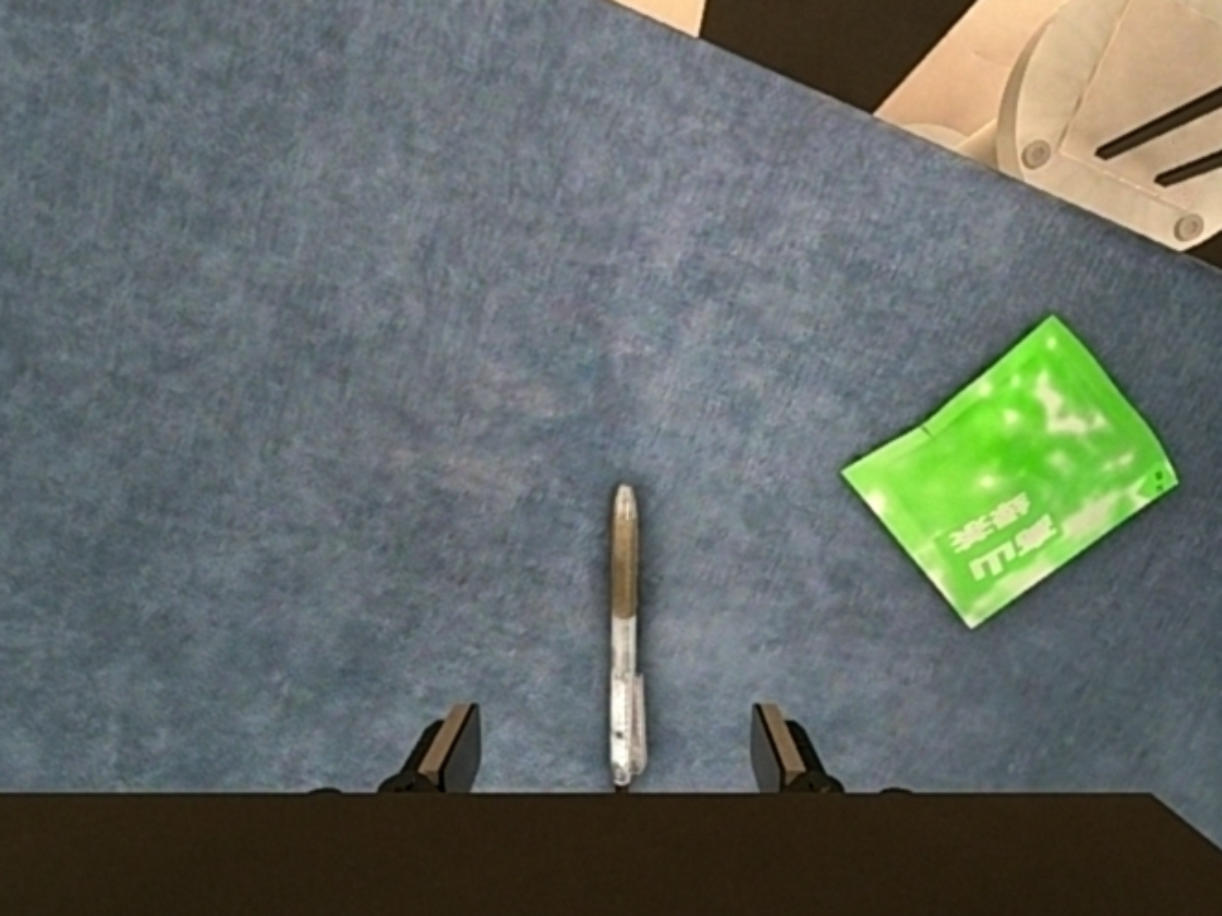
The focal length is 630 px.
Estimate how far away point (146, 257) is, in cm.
23.8
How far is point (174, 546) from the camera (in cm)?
26.1
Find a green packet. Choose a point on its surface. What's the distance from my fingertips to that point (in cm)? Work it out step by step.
Where the fingertips would meet: at (616, 719), depth ≈ 20.3 cm
Green packet: at (957, 509), depth ≈ 25.4 cm
Forward = object depth - fingertip depth = 25.4 - 20.3 = 5.1 cm
Right of the fingertips ≈ 13.7 cm
Down from the fingertips ≈ -6.8 cm
Total distance = √(forward² + right² + down²) = √(5.1² + 13.7² + (-6.8)²) = 16.1 cm
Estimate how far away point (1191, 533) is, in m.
0.263
